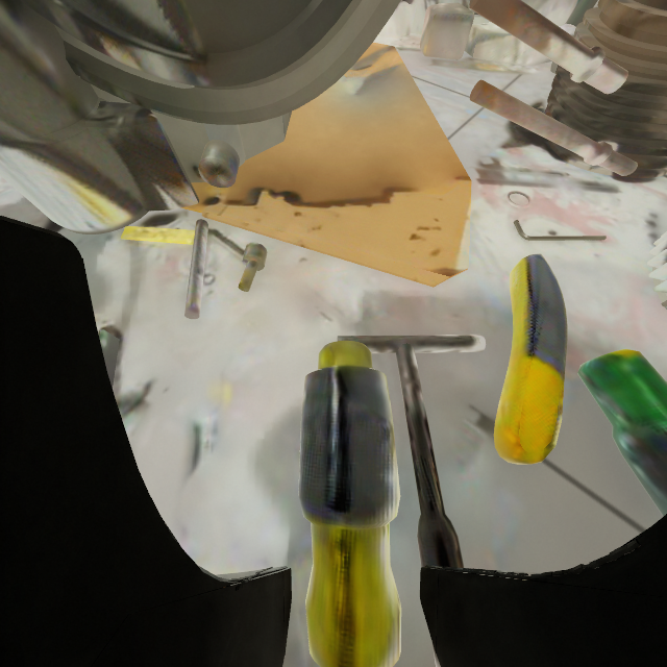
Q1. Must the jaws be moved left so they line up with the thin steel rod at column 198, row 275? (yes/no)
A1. Yes.

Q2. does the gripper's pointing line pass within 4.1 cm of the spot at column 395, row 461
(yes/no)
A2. Yes.

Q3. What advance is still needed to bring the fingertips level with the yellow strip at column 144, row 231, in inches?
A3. Around 4.1 in.

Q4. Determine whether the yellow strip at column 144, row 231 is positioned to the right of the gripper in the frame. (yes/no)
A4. No.

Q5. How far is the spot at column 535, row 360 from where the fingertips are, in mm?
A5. Around 119 mm.

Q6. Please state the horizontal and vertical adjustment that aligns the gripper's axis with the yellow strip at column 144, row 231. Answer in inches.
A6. Left: 5.5 in; up: 5.6 in.

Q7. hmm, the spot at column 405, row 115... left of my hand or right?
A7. Right.

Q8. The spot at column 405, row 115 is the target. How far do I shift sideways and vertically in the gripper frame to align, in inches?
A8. Right: 2.5 in; up: 11.0 in.

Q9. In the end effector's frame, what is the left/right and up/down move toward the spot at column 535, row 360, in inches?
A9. Right: 3.6 in; up: 2.4 in.

